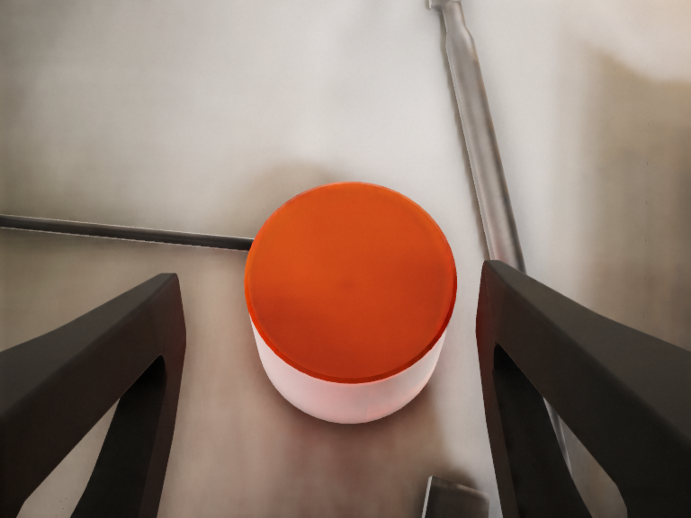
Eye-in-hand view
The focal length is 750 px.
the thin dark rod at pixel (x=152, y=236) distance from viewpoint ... 0.151 m
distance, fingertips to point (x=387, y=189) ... 0.021 m
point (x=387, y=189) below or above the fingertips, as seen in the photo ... above
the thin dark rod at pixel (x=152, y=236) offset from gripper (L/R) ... 0.036 m left
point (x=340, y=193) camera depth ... 0.120 m
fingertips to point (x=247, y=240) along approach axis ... 0.027 m
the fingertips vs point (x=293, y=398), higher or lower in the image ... higher
